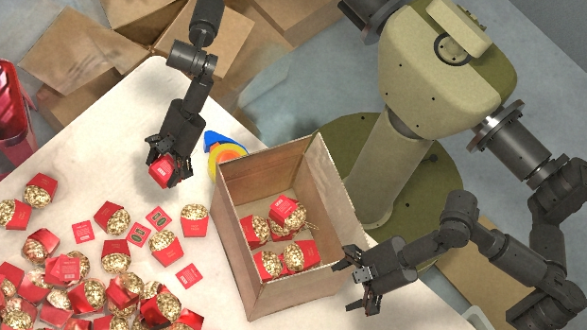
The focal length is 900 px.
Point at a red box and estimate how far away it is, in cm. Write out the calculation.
Position in the image: (115, 292)
Opposite edges: (112, 303), (138, 277)
Size in the image = √((138 − 112)² + (303 − 277)²) = 37 px
Real size ≈ 8.8 cm
Depth = focal length × real size ÷ size in the image = 900 × 8.8 ÷ 37 = 214.1 cm
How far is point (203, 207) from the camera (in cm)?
237.2
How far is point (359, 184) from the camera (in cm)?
262.6
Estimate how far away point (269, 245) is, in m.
2.37
